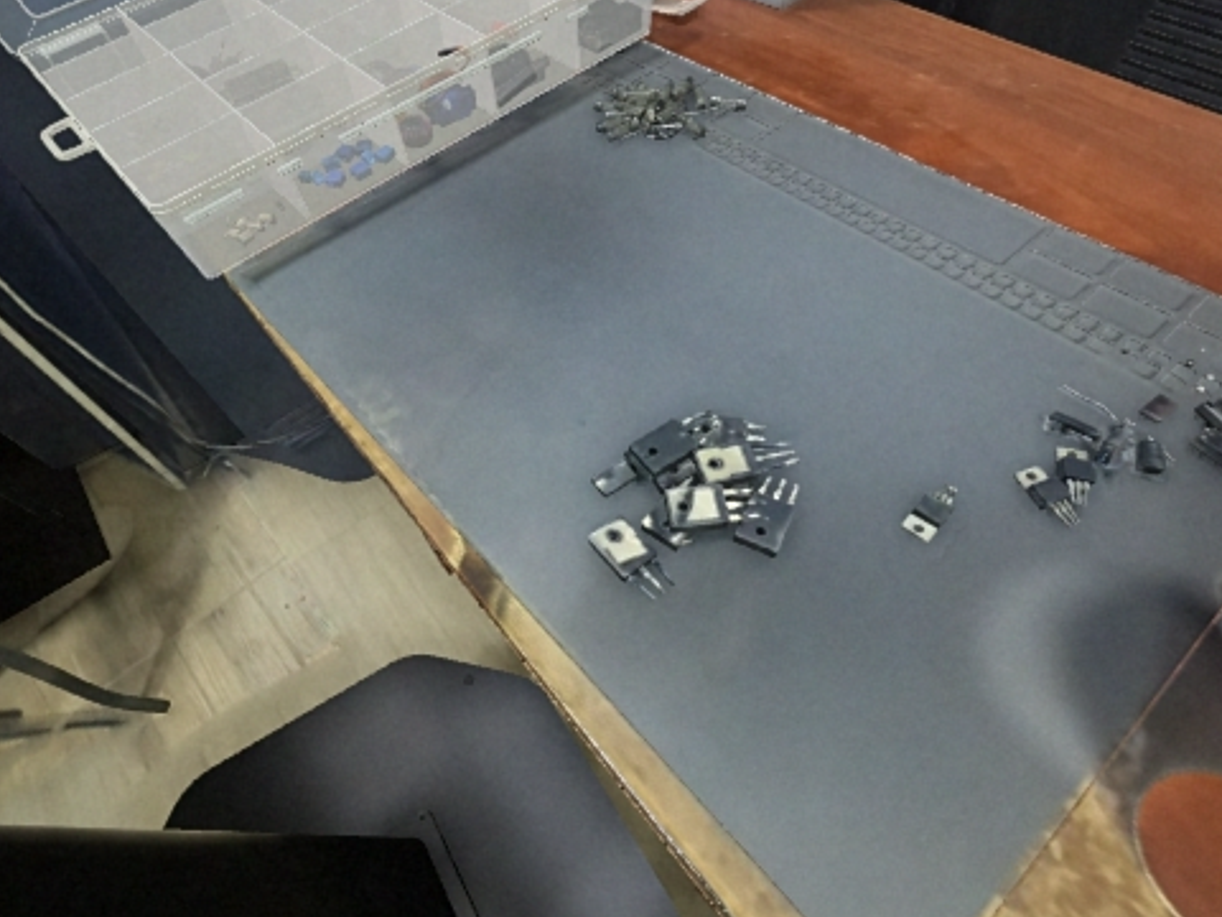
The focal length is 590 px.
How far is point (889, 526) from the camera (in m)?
0.210
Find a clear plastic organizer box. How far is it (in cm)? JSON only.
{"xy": [314, 98], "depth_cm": 32.0}
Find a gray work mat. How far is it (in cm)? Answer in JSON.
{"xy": [966, 750], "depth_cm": 17.5}
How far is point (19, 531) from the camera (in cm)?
117.7
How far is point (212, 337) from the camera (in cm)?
104.0
